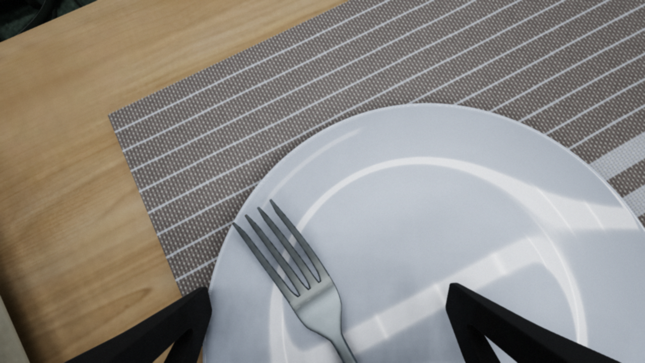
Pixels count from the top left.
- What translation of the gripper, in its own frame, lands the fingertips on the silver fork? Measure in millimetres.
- left 2 mm / down 15 mm / forward 9 mm
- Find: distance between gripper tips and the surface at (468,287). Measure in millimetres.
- around 71 mm
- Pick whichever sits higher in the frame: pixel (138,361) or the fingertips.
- the fingertips
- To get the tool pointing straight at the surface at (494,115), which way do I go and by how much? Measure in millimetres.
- right 81 mm / up 70 mm
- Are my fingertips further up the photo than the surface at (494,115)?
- no
